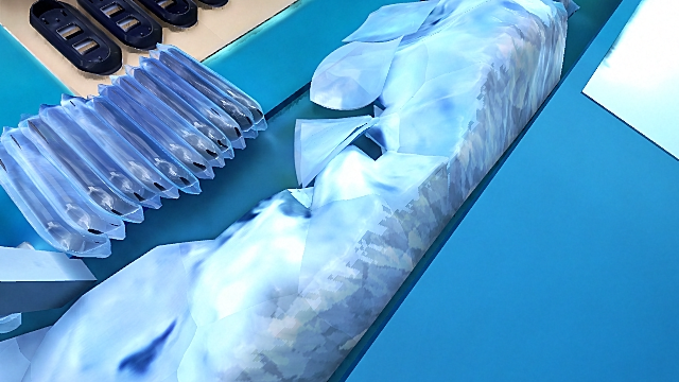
### Find the depth of the spot at pixel column 349, row 151. Use a full sentence.
The picture puts the spot at pixel column 349, row 151 at a depth of 0.35 meters.

### Find the depth of the bagged housing at column 181, row 173. Use a full sentence.
The picture puts the bagged housing at column 181, row 173 at a depth of 0.27 meters.

### Find the depth of the crumpled bag at column 521, row 98. Use a full sentence.
The picture puts the crumpled bag at column 521, row 98 at a depth of 0.39 meters.

### Find the depth of the spot at pixel column 422, row 240. Use a full sentence.
The picture puts the spot at pixel column 422, row 240 at a depth of 0.32 meters.

### Find the depth of the spot at pixel column 198, row 376. Use a full sentence.
The picture puts the spot at pixel column 198, row 376 at a depth of 0.21 meters.

### Find the depth of the plastic bag at column 362, row 72. Use a full sentence.
The picture puts the plastic bag at column 362, row 72 at a depth of 0.38 meters.

### what depth is the spot at pixel column 533, row 79 at
Use a full sentence.
The estimated depth of the spot at pixel column 533, row 79 from the camera is 0.38 meters.

